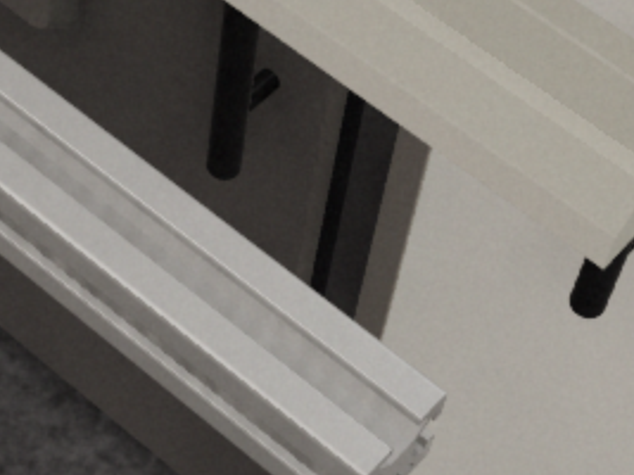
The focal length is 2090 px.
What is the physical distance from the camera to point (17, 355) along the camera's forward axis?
997 millimetres

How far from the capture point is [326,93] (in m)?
0.664

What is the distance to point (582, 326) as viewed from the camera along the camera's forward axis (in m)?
0.723

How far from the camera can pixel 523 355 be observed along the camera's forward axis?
760 millimetres

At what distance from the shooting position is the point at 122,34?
72.6 cm

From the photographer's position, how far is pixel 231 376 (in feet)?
1.012

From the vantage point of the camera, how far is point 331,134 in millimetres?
689

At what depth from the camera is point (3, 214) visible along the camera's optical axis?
0.337 meters

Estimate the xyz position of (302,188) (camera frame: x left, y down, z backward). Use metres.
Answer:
(0.005, -0.017, -0.710)

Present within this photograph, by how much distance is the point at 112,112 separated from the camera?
766 millimetres

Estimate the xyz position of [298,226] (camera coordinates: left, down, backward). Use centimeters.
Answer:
(0.7, -0.4, -72.8)

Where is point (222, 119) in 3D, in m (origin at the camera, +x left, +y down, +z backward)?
(0.030, -0.037, -0.665)
